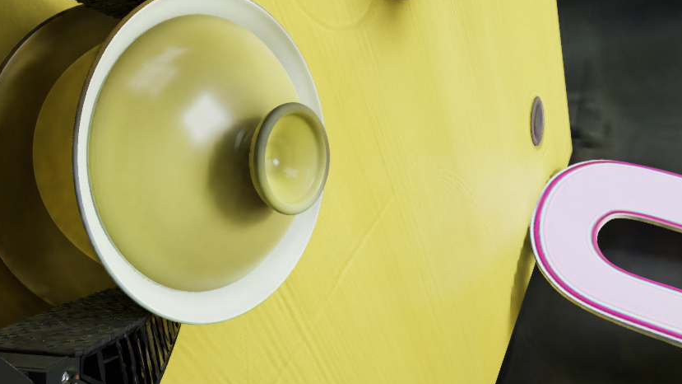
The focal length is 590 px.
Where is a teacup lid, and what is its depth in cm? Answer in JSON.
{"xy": [165, 185], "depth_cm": 14.0}
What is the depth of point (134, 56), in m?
0.14
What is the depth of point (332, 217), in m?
0.32
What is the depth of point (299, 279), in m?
0.29
